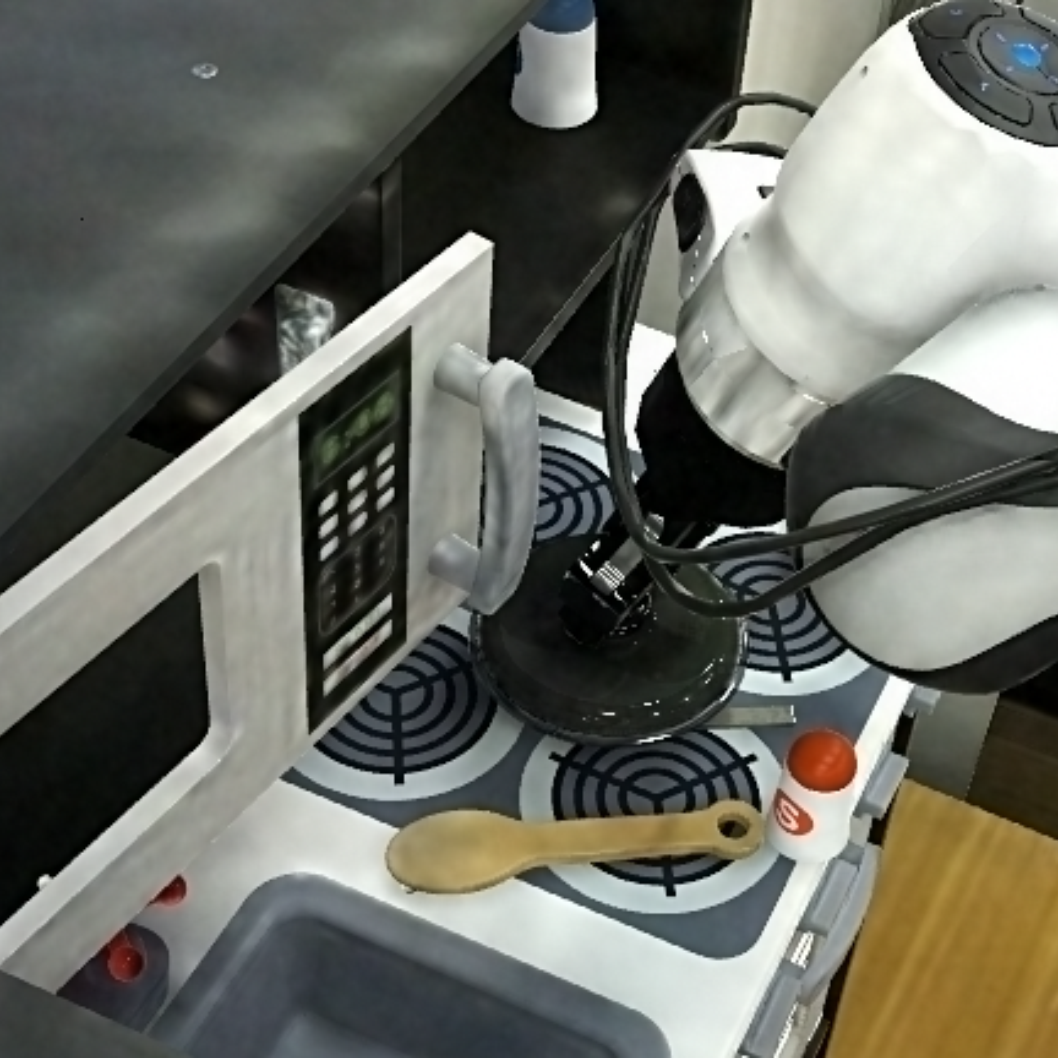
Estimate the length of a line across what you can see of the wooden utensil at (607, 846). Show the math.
Physical size ≈ 15.8 cm
Endpoints: (384, 854), (763, 841)
Apparent size = √((763 − 384)² + (854 − 841)²) = 379 px
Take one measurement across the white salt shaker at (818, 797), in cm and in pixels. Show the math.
Physical size ≈ 3.2 cm
Endpoints: (779, 784), (851, 808)
Apparent size = √((851 − 779)² + (808 − 784)²) = 76 px
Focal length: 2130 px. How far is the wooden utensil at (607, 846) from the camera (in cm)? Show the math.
Depth = focal length × physical size ÷ apparent size = 2130 × 15.8 ÷ 379 = 88.8 cm
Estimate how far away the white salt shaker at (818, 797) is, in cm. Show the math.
Depth = focal length × physical size ÷ apparent size = 2130 × 3.2 ÷ 76 = 89.7 cm
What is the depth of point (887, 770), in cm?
101.8
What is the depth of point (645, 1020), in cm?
84.2
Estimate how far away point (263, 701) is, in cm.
61.6
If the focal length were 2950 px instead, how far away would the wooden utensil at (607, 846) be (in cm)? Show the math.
Depth = focal length × physical size ÷ apparent size = 2950 × 15.8 ÷ 379 = 123.0 cm
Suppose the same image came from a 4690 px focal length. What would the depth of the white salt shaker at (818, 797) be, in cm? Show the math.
Depth = focal length × physical size ÷ apparent size = 4690 × 3.2 ÷ 76 = 197.5 cm
